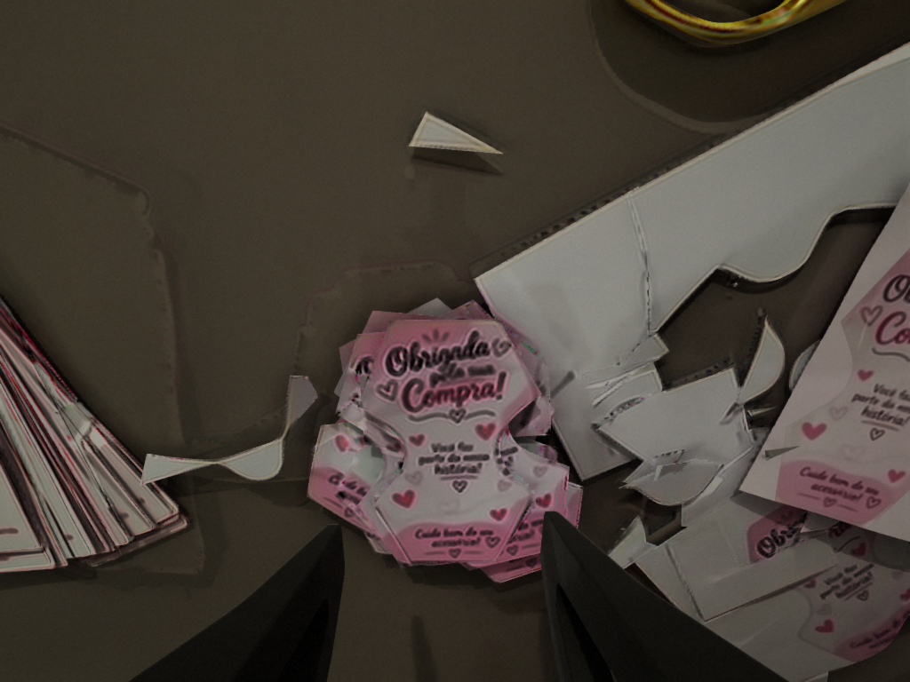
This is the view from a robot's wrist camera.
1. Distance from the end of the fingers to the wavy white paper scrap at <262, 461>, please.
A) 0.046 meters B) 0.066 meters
B)
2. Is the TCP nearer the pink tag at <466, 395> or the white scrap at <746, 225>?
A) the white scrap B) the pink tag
B)
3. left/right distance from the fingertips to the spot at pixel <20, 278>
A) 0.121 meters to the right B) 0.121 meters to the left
B)
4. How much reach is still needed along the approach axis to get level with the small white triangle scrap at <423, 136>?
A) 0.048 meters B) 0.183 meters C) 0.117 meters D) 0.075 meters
A)
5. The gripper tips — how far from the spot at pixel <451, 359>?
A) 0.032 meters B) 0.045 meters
B)
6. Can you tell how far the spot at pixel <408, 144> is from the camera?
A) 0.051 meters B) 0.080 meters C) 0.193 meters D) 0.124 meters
D)
